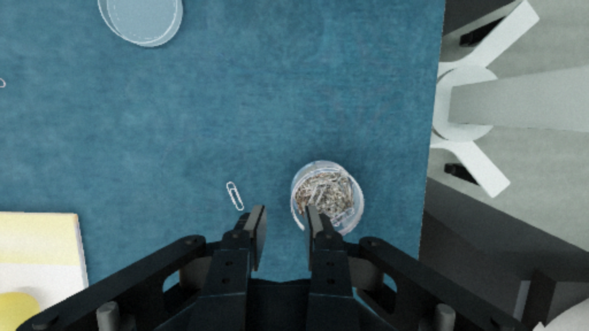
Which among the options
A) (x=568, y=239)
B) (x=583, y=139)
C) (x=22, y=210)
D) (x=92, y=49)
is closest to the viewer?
(x=92, y=49)

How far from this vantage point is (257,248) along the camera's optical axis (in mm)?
124

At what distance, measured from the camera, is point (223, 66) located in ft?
0.700

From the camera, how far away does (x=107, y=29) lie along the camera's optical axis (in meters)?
0.206

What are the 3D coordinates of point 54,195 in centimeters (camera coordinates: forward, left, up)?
(23.4, 21.9, -2.8)

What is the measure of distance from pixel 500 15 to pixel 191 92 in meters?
1.147

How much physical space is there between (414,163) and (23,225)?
0.360 m

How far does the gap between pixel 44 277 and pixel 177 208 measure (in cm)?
14.5

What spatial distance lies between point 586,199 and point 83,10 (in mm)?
1606

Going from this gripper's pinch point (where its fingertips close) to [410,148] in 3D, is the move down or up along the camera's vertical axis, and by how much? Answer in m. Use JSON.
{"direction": "up", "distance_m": 0.051}

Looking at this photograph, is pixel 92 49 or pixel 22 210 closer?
pixel 92 49

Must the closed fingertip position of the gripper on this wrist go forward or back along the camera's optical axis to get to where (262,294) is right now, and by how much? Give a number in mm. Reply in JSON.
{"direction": "back", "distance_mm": 75}

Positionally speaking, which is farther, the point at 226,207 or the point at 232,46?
the point at 226,207

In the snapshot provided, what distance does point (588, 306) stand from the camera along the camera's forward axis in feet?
0.778

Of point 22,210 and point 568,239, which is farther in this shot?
point 568,239

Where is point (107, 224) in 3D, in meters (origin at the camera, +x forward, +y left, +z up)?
(0.240, 0.175, -0.056)

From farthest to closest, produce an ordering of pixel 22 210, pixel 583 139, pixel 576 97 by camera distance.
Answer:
pixel 583 139
pixel 576 97
pixel 22 210

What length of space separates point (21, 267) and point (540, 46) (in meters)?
1.418

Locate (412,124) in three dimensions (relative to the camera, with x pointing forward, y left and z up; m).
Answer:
(0.226, -0.104, 0.036)

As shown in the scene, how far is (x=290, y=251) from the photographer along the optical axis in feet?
0.817

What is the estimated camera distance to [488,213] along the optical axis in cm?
44.5

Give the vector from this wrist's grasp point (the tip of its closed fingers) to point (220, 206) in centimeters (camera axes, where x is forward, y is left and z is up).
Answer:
(8.5, 6.3, -0.2)

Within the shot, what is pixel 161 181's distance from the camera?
0.763ft

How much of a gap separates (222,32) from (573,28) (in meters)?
1.309

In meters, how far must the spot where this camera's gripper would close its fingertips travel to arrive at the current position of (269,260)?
0.114

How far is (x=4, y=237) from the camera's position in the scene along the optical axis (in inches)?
9.22

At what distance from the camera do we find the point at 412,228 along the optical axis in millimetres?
246
